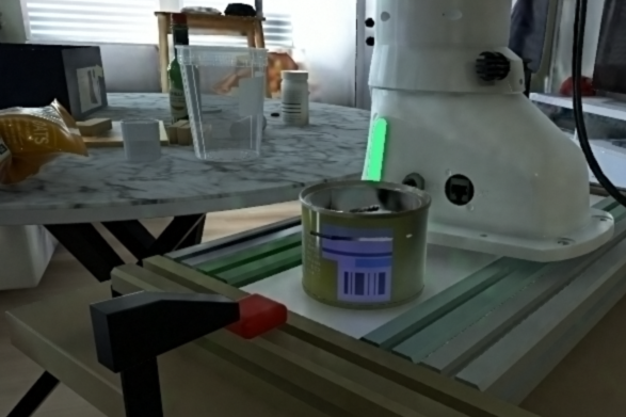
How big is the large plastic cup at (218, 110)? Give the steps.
True size ~ 14.1 cm
Opposite edges: (217, 161), (221, 46)
Size in pixels = sqrt((221 - 217)**2 + (161 - 46)**2) = 115 px
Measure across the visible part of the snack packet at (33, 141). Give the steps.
True size ~ 6.7 cm
Opposite edges: (27, 107), (39, 172)
Size in pixels = sqrt((39 - 27)**2 + (172 - 107)**2) = 66 px
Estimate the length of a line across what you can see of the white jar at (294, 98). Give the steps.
True size ~ 8.1 cm
Opposite edges: (294, 80), (295, 126)
Size in pixels = sqrt((295 - 294)**2 + (126 - 80)**2) = 46 px
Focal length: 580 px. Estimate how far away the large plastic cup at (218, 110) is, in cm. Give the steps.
Depth = focal length * true size / size in pixels = 580 * 14.1 / 115 = 71.1 cm
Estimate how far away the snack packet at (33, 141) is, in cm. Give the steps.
Depth = focal length * true size / size in pixels = 580 * 6.7 / 66 = 58.9 cm
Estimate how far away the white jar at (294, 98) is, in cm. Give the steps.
Depth = focal length * true size / size in pixels = 580 * 8.1 / 46 = 102.1 cm
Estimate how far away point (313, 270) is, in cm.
35.8
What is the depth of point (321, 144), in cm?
89.2
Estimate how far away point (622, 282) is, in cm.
45.8
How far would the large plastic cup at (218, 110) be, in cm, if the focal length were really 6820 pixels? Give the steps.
Depth = focal length * true size / size in pixels = 6820 * 14.1 / 115 = 836.2 cm
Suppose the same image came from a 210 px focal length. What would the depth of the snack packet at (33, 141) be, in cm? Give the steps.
Depth = focal length * true size / size in pixels = 210 * 6.7 / 66 = 21.3 cm
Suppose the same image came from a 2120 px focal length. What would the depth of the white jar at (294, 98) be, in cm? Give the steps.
Depth = focal length * true size / size in pixels = 2120 * 8.1 / 46 = 373.3 cm
